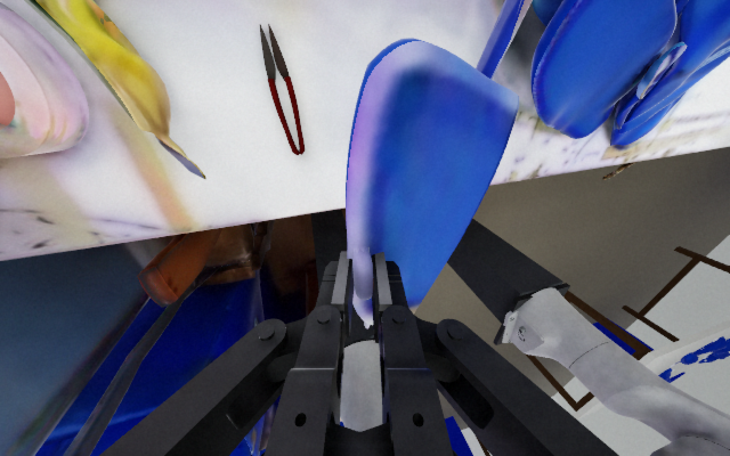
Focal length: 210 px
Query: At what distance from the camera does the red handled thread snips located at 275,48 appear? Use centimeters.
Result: 19.2 centimeters or so.
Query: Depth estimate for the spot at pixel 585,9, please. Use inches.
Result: The camera is 6.7 inches from the spot at pixel 585,9.
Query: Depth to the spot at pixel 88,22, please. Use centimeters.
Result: Roughly 14.9 centimeters.
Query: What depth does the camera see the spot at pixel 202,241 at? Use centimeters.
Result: I'd estimate 40.0 centimeters.
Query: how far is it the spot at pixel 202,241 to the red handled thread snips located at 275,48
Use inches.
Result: It's about 14.1 inches.
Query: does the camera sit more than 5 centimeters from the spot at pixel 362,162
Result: Yes
